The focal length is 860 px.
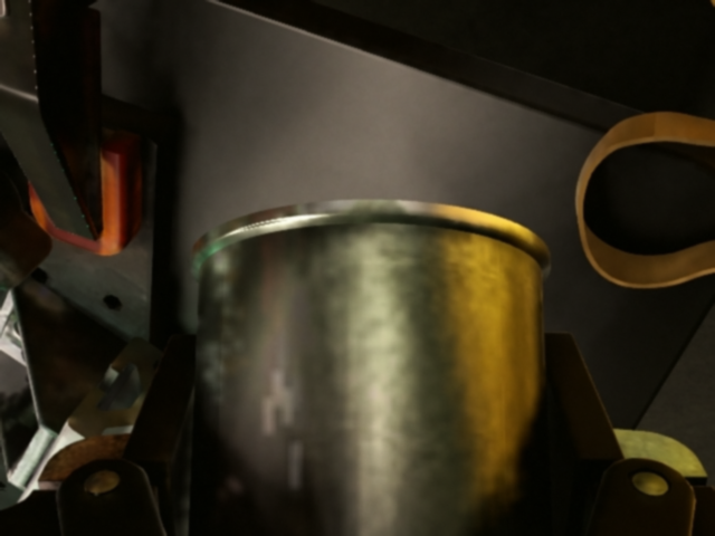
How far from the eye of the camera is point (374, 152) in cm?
21.7

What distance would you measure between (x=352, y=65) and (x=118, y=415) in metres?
0.121

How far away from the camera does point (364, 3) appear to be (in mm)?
990

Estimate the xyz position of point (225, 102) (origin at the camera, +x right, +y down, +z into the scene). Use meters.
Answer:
(-0.034, -0.043, 0.222)

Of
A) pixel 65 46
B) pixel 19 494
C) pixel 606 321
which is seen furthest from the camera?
pixel 19 494

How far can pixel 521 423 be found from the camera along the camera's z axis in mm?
124

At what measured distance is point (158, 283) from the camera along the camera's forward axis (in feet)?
0.847

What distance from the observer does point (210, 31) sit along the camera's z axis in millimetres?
212

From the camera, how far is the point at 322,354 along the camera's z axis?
4.65 inches

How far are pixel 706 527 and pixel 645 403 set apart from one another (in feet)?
0.422

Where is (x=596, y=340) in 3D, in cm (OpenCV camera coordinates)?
(6.4, 1.9, 23.0)

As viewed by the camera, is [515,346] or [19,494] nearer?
[515,346]

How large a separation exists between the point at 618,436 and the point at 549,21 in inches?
34.44

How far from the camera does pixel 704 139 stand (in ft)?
0.582

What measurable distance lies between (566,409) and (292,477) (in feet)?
0.147

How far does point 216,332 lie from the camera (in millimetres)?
131

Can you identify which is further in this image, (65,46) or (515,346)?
(65,46)
